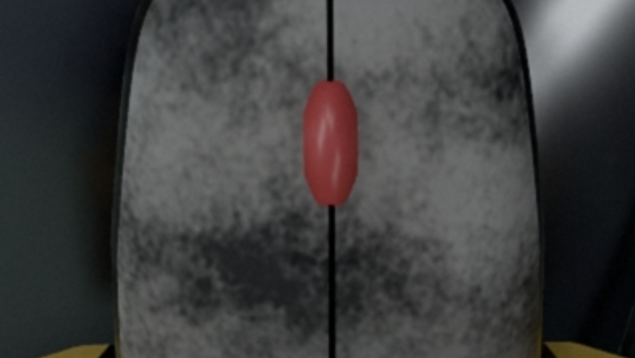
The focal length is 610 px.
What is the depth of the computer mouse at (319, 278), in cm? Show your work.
True size: about 5.1 cm
Opposite edges: (111, 278), (544, 278)
Size in pixels = 544 - 111 = 433 px
Distance = focal length * true size / size in pixels = 610 * 5.1 / 433 = 7.2 cm
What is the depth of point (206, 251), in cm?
6.8
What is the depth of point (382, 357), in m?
0.07
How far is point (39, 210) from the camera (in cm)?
10.0
